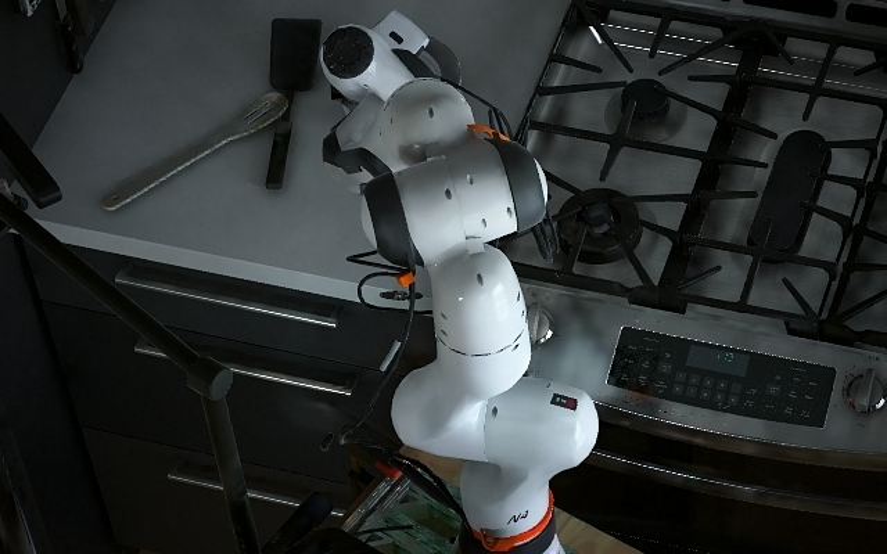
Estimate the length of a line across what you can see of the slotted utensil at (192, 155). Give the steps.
Real size ≈ 30.7 cm
Edge pixels: (107, 210), (285, 97)
Size in pixels = sqrt((285 - 107)^2 + (210 - 97)^2) = 211 px
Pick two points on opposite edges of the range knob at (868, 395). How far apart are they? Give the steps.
Real size ≈ 5.2 cm
Edge pixels: (855, 376), (877, 409)
Size in pixels = sqrt((877 - 855)^2 + (409 - 376)^2) = 40 px
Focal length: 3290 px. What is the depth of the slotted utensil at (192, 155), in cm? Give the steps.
Distance from the camera = focal length * real size / size in pixels = 3290 * 30.7 / 211 = 478.7 cm
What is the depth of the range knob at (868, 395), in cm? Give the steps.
Distance from the camera = focal length * real size / size in pixels = 3290 * 5.2 / 40 = 427.7 cm
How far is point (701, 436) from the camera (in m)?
4.299
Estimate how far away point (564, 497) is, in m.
4.634
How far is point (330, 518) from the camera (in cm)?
499.7
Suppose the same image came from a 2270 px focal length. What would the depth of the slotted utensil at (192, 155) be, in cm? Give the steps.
Distance from the camera = focal length * real size / size in pixels = 2270 * 30.7 / 211 = 330.3 cm
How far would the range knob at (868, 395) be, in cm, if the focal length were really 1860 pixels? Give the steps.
Distance from the camera = focal length * real size / size in pixels = 1860 * 5.2 / 40 = 241.8 cm
